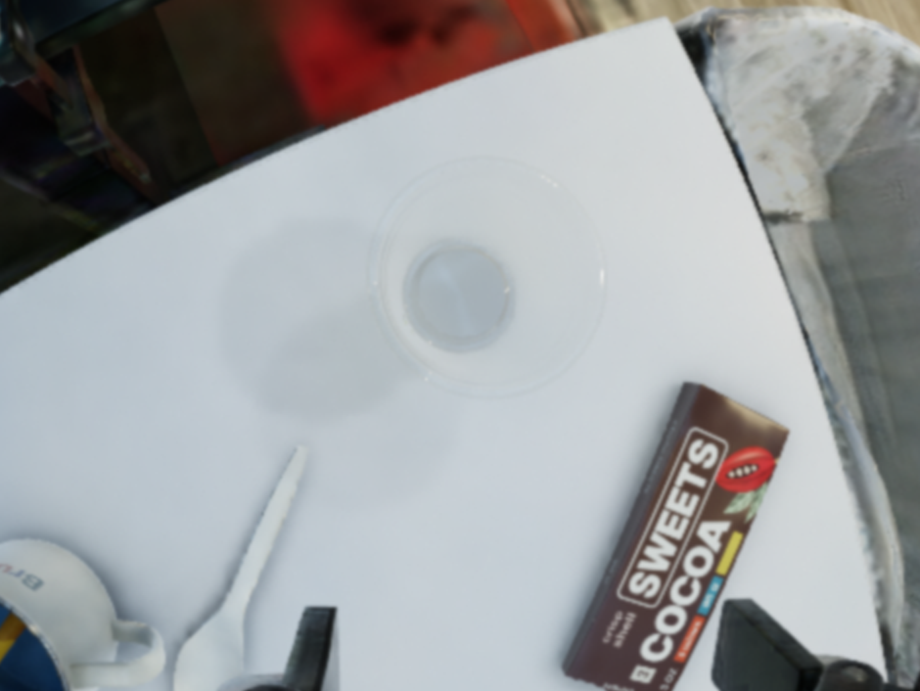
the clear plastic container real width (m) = 0.094
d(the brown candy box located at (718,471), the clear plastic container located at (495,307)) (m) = 0.141
